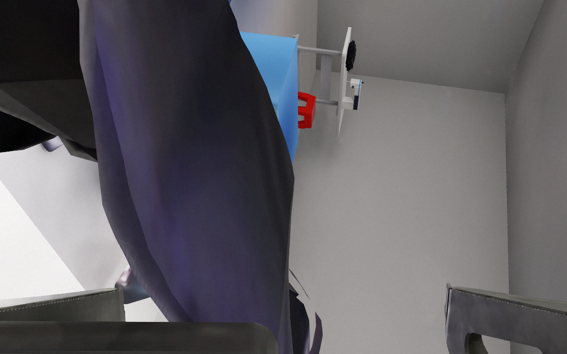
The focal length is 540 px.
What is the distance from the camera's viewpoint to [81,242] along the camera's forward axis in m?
1.258

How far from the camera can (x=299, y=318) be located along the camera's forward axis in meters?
0.371

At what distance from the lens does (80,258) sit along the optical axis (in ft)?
4.142

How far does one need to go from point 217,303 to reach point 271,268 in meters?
0.049

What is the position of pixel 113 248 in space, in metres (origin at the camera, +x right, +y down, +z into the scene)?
(-0.448, 0.190, 1.436)

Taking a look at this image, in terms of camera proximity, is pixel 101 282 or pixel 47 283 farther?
pixel 101 282

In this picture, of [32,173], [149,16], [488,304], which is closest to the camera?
[488,304]

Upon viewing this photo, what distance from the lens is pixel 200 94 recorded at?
21.0cm

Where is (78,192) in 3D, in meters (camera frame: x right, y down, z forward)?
(-0.457, 0.034, 1.211)

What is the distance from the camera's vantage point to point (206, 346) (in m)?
0.074

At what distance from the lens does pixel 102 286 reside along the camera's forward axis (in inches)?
55.11

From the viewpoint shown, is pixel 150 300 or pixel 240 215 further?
pixel 150 300

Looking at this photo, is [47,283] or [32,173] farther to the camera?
[32,173]

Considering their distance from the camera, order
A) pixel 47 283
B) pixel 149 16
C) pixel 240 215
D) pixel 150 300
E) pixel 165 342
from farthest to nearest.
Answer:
pixel 150 300 > pixel 47 283 > pixel 240 215 > pixel 149 16 > pixel 165 342

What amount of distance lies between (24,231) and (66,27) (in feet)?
2.066

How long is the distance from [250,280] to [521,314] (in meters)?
0.118

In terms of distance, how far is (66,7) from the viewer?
0.235 meters

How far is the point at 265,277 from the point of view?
222 millimetres

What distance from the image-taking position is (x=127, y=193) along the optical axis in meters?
0.146

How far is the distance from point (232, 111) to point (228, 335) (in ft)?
0.521

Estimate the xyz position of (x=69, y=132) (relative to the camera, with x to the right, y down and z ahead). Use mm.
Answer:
(-134, -28, 340)

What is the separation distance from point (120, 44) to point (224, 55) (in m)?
0.080

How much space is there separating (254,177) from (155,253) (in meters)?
0.083
